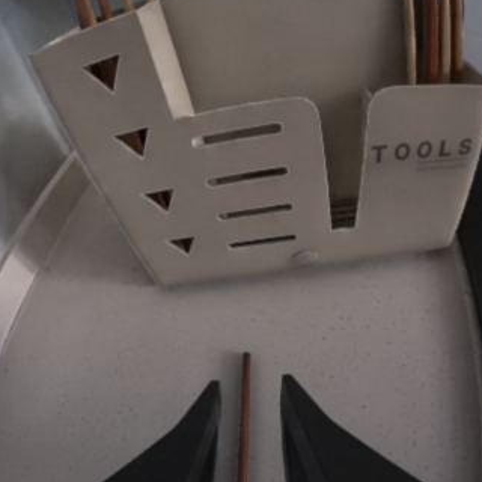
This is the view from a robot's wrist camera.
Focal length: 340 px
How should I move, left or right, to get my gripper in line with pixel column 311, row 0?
Right
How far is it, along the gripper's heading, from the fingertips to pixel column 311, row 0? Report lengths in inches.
Around 3.3 in
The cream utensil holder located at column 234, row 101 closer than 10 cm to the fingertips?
No
